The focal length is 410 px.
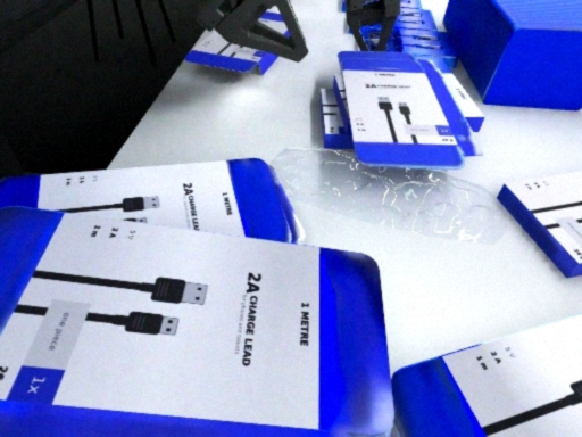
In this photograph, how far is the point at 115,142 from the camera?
1.72 meters

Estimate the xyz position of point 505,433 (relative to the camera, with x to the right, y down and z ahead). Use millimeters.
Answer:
(109, 109, 211)

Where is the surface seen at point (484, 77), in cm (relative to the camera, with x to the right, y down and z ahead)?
(25.4, -18.4, 54.2)

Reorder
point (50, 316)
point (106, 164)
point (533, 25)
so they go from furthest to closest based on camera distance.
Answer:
point (106, 164)
point (533, 25)
point (50, 316)

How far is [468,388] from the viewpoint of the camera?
22.4cm

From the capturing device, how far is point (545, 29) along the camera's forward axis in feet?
1.54

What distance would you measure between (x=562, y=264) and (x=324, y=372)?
259mm

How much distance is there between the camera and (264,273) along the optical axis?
23.6 cm

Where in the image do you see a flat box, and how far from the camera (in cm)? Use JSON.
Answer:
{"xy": [429, 120], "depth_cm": 43.5}

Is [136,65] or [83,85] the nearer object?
[83,85]

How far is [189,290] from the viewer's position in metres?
0.22

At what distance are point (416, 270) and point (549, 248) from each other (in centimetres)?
12.1

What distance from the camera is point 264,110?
1.715ft

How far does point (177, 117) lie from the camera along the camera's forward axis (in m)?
0.51

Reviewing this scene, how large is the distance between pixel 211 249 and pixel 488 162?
0.35 m

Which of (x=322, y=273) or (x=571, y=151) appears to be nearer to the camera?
(x=322, y=273)

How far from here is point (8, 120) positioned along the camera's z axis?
5.950 ft

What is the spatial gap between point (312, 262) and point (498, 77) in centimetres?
41.9
